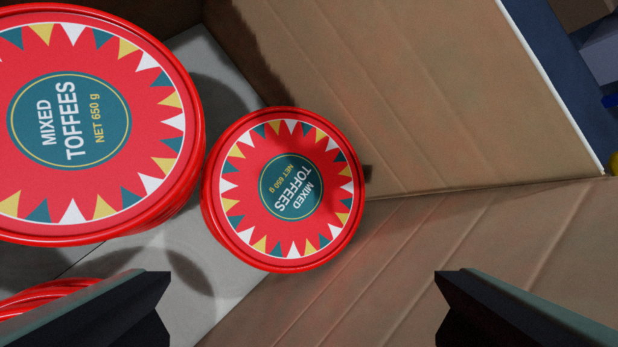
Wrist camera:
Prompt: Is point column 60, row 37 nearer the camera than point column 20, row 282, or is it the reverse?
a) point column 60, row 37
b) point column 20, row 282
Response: a

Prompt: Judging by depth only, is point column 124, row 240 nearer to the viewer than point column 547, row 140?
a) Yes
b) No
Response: b

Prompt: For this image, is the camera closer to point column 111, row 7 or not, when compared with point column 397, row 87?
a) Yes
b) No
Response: b

